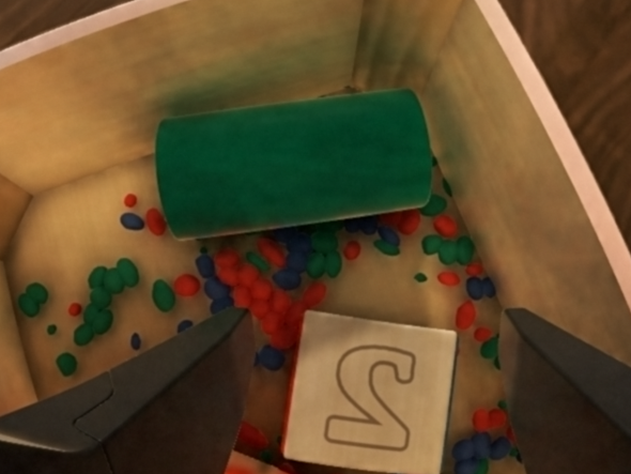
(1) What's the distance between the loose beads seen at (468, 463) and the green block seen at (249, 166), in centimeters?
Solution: 8.7 centimeters
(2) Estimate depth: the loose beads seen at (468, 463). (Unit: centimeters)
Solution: 11.7 centimeters
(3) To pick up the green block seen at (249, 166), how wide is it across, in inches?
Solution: 1.1 inches
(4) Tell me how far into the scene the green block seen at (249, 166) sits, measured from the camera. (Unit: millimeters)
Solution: 110 millimeters
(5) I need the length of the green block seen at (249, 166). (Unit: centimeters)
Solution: 5.8 centimeters
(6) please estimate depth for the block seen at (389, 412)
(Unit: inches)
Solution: 3.8 inches
